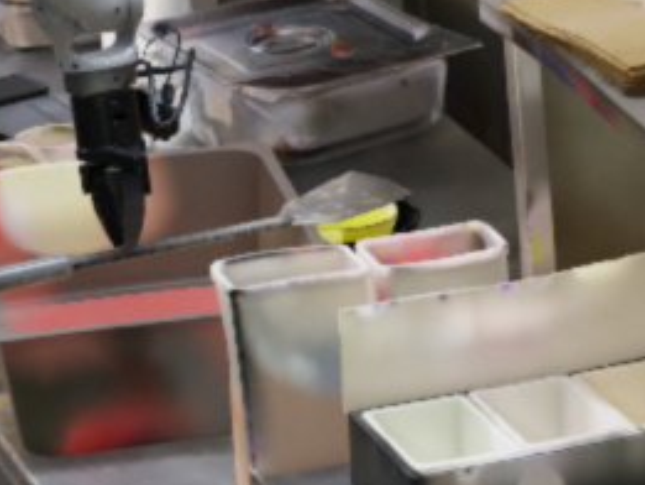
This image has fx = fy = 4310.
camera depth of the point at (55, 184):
4.78 m
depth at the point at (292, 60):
5.25 m
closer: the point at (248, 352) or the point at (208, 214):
the point at (248, 352)
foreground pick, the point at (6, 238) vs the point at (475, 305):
the point at (475, 305)
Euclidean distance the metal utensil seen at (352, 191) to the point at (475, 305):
0.50 m
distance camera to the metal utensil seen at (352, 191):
4.60 m
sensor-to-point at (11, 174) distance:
4.77 m
